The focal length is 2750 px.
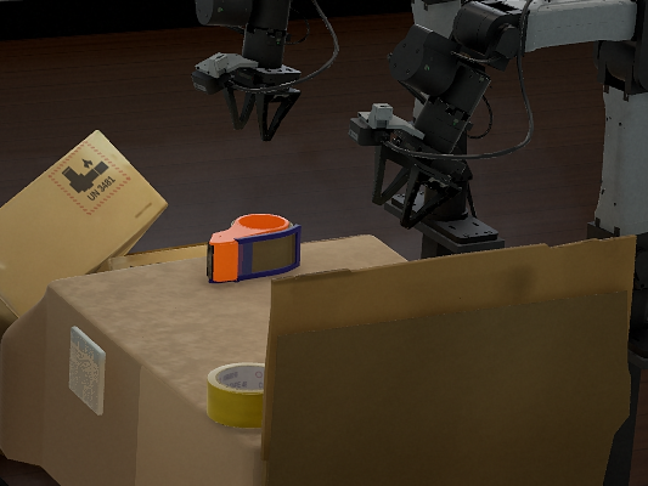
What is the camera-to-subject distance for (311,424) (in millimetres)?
3254

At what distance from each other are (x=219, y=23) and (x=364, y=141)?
49.5cm

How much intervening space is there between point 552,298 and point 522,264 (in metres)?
0.070

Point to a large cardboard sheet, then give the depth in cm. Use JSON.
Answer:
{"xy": [378, 287], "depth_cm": 324.3}

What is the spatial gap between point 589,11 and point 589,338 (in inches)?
15.97

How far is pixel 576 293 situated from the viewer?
3385mm

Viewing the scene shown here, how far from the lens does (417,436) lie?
131.23 inches

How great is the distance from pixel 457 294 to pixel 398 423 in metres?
0.171

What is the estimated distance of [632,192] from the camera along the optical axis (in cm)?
355.2

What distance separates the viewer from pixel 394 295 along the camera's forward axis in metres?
3.258

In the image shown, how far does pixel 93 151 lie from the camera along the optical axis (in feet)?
13.797

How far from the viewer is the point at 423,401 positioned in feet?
10.890

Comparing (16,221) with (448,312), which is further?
(16,221)

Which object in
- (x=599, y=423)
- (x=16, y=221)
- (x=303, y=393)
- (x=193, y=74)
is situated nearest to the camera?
(x=303, y=393)

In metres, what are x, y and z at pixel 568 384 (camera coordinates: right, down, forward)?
(0.303, 0.176, 3.416)

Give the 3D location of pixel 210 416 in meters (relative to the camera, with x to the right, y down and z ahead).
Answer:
(-0.137, 0.210, 3.338)

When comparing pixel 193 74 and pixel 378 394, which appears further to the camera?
pixel 193 74

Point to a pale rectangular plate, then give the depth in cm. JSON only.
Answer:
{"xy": [91, 368], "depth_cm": 358.5}

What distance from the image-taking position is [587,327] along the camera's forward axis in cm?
339.9
